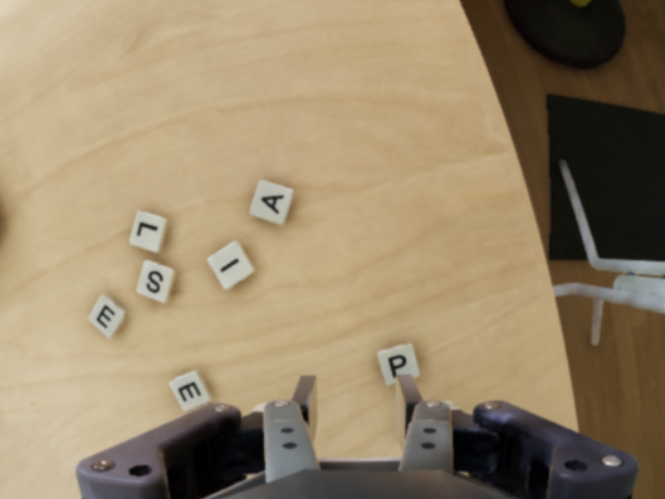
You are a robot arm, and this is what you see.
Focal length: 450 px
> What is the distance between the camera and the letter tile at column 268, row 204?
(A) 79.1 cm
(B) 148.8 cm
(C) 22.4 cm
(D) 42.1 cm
(C)
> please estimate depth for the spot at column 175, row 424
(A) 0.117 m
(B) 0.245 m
(A)
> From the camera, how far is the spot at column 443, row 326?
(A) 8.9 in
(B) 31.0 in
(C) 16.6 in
(A)
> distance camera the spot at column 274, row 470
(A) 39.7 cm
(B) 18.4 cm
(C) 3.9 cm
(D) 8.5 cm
(D)
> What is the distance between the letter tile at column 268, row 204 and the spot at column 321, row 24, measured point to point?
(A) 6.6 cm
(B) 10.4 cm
(B)
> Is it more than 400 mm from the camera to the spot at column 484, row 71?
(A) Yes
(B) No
(B)
